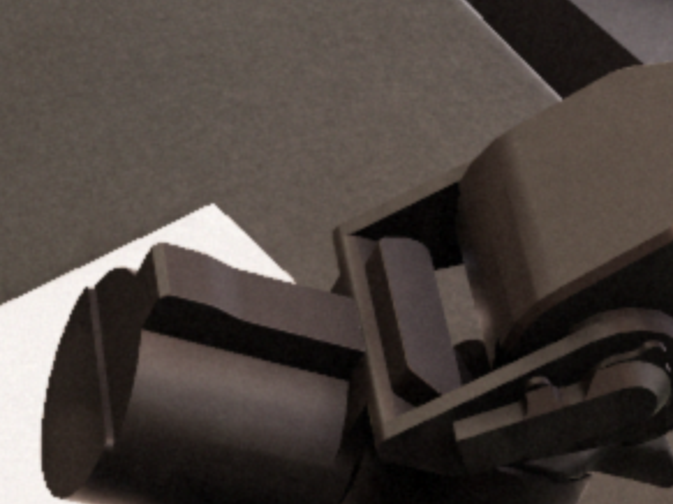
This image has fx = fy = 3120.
What is the depth value of the point at x=102, y=112? I need it in inches.

approximately 46.8 in

How much further from the camera does the point at x=519, y=38 appear to be than the point at x=135, y=317? I need it in inches.

approximately 22.0 in

depth of the point at x=657, y=116
I need it in inches.

approximately 28.2 in

Give me the depth of the point at x=570, y=84. I need it in inches.

approximately 49.4 in

